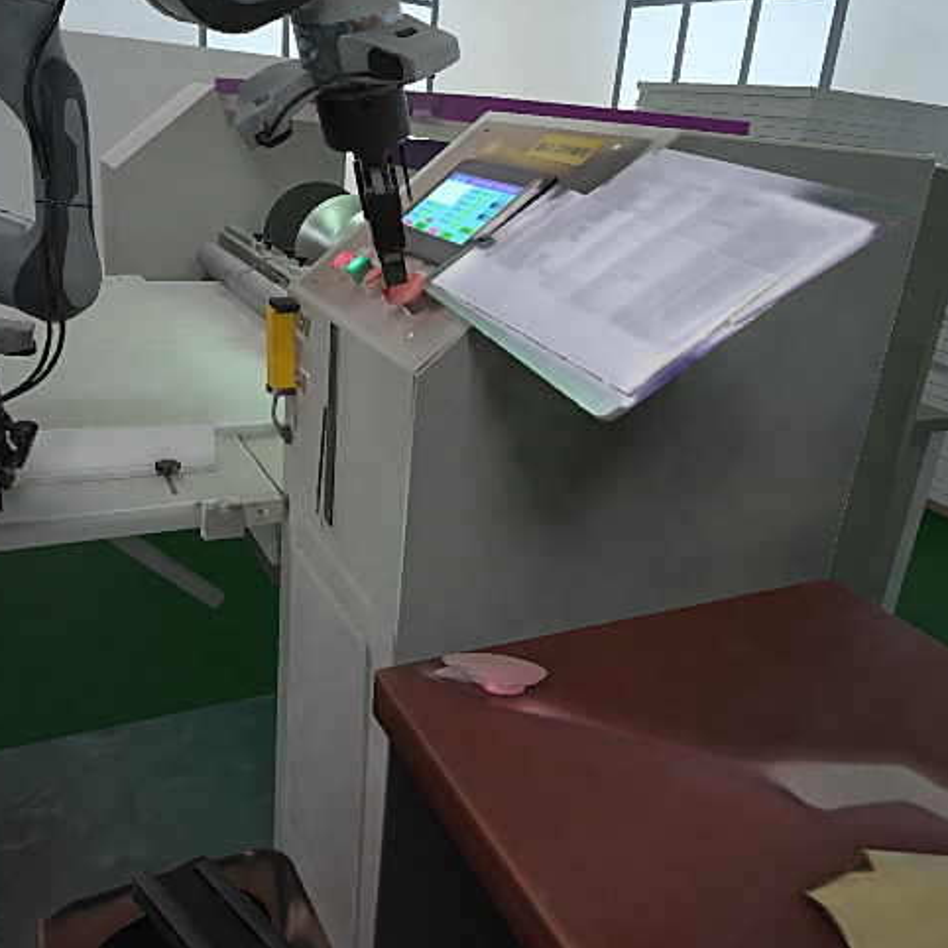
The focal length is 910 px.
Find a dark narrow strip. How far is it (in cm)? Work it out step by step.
Pixel: (333, 431)
Endpoints: (327, 523), (335, 324)
Apparent size = √((335 - 327)² + (523 - 324)²) = 199 px
Physical size ≈ 23.1 cm
Distance = focal length × physical size / apparent size = 910 × 23.1 / 199 = 105.6 cm
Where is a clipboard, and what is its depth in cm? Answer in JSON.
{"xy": [622, 276], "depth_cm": 73.9}
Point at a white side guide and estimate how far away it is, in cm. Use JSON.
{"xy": [138, 451], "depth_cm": 120.7}
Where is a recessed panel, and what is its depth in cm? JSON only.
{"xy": [323, 689], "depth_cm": 112.5}
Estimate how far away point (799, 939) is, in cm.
64.2
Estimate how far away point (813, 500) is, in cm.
113.6
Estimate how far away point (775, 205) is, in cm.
71.6
